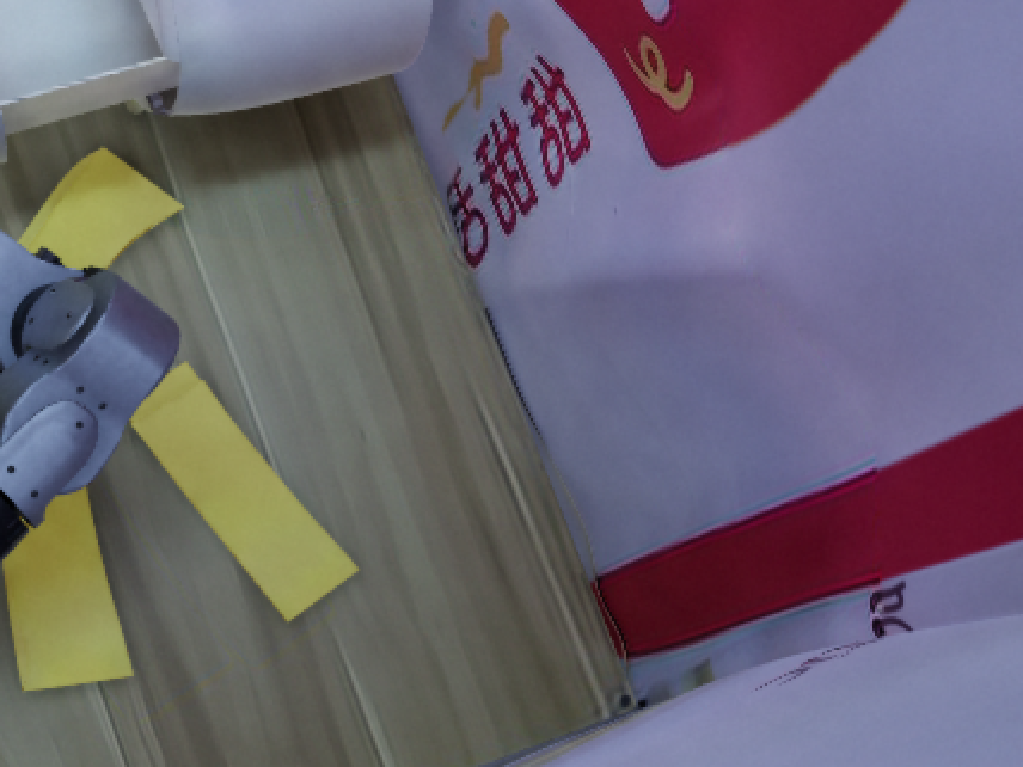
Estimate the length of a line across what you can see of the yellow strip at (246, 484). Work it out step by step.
Physical size ≈ 5.0 cm
Opposite edges: (205, 518), (269, 466)
Apparent size = √((269 − 205)² + (518 − 466)²) = 82 px
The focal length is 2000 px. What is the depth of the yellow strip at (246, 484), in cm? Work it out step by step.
Depth = focal length × physical size / apparent size = 2000 × 5.0 / 82 = 122.0 cm
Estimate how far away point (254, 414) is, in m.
1.198
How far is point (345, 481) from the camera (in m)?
1.196
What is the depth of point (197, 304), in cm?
120.9
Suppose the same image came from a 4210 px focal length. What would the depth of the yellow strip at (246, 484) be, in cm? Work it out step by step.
Depth = focal length × physical size / apparent size = 4210 × 5.0 / 82 = 256.7 cm
